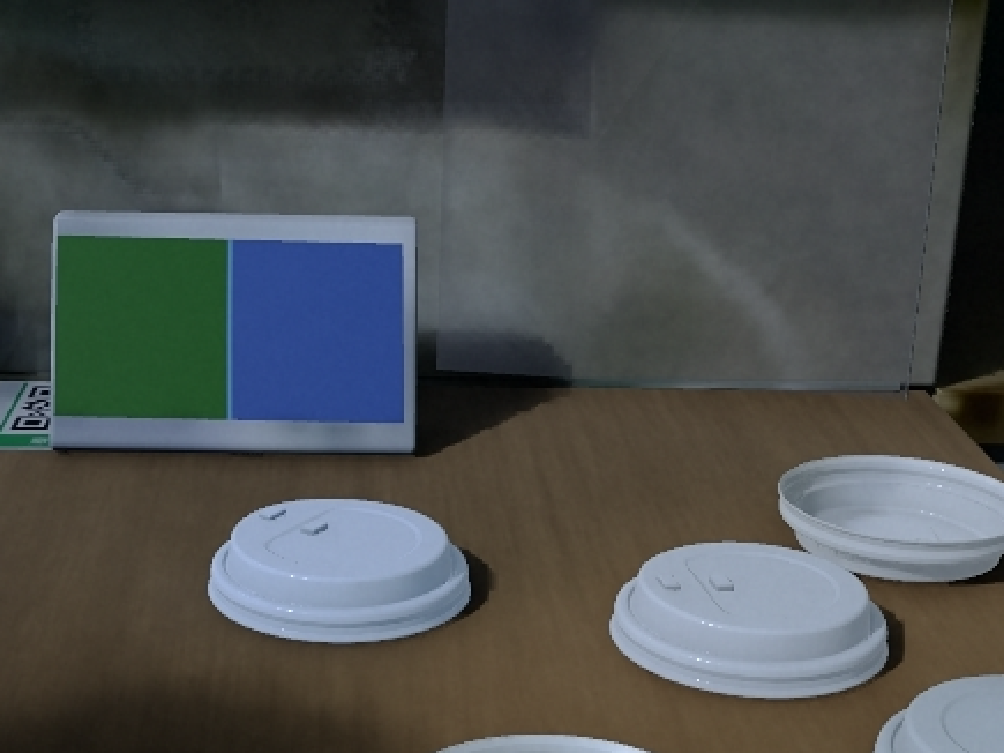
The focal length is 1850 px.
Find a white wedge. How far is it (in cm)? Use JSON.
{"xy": [174, 354], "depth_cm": 68.6}
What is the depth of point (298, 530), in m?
0.57
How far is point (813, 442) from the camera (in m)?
0.72
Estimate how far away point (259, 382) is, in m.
0.69
